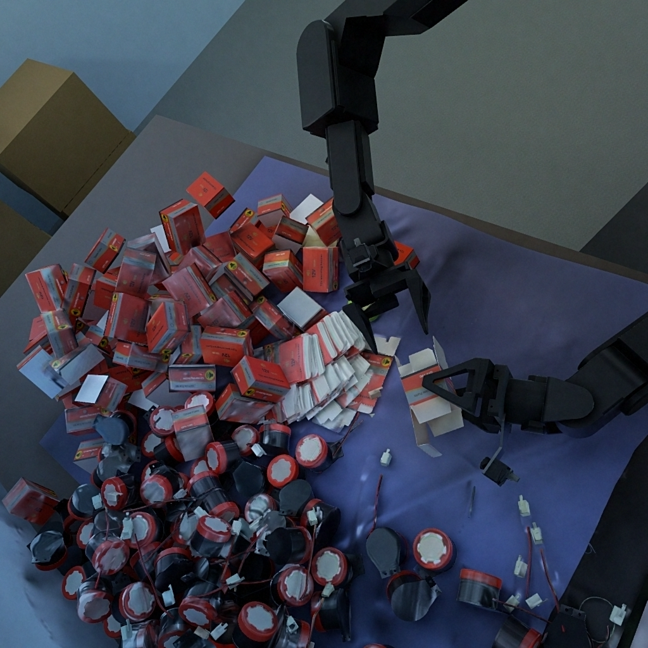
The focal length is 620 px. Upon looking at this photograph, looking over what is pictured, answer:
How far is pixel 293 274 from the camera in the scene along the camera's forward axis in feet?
3.762

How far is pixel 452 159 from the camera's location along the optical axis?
2188 millimetres

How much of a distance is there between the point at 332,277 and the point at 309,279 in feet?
0.137

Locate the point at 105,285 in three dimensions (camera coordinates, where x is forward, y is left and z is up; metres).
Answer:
(1.132, 0.402, 0.071)

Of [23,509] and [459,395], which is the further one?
[23,509]

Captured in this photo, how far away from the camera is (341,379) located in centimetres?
101.2

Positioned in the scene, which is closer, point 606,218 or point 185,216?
point 185,216

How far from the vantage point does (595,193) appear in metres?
1.880

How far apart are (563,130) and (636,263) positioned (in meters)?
0.773

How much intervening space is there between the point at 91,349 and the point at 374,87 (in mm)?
676

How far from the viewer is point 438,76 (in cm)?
242.4

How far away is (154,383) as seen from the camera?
1118 mm

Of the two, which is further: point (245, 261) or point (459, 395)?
point (245, 261)

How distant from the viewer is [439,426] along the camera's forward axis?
0.841 metres

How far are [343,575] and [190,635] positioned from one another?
218mm

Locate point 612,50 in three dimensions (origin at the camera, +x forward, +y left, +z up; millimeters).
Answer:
(2120, -991, 941)

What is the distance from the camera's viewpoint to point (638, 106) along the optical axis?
196.4 centimetres
